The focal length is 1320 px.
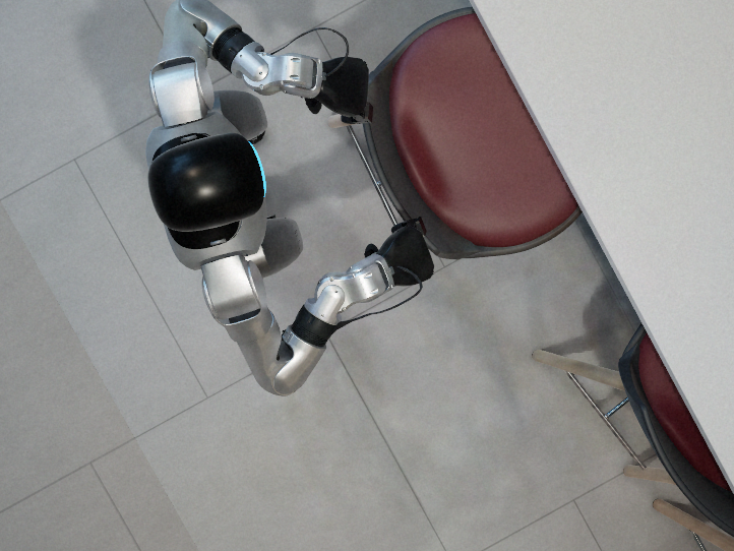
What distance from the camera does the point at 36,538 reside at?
2.93 m

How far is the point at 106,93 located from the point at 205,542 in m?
1.02

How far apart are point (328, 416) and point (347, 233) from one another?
409 mm

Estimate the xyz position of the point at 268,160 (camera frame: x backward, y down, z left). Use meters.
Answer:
(-2.910, -0.254, 0.216)

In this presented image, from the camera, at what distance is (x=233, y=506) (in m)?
2.94

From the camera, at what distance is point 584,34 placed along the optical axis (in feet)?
6.74

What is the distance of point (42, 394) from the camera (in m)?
2.92

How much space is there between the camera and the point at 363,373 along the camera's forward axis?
2.94 meters

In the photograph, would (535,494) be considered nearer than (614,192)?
No

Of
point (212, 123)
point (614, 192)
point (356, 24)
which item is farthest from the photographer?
point (356, 24)

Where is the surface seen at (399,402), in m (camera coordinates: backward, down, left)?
(-2.943, 0.282, -0.071)

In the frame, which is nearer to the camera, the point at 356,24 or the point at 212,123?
the point at 212,123

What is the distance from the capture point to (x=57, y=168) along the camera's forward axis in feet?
9.50

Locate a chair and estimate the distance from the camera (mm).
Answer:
[673,414], 2342 mm

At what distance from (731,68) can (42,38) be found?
1530mm

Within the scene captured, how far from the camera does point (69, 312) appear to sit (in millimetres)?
2912

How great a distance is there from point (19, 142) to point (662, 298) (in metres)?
1.51

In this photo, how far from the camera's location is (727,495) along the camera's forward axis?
2.37 m
